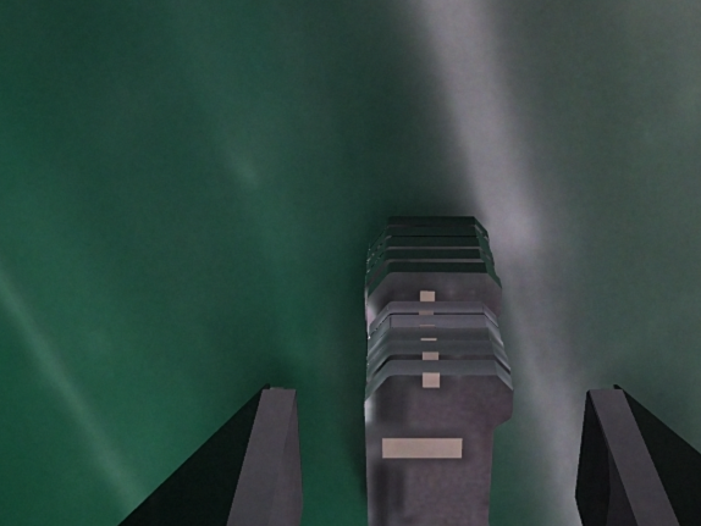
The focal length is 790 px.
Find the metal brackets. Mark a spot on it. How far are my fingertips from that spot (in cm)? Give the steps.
Where the fingertips would meet: pixel (440, 436), depth ≈ 15.2 cm
Metal brackets: pixel (470, 283), depth ≈ 12.9 cm
Forward = object depth - fingertip depth = 12.9 - 15.2 = -2.3 cm
Right of the fingertips ≈ 0.4 cm
Down from the fingertips ≈ -3.2 cm
Total distance = √(forward² + right² + down²) = √((-2.3)² + 0.4² + (-3.2)²) = 4.0 cm
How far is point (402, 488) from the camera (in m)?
0.118
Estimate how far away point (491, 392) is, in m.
0.111
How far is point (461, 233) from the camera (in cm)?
14.1
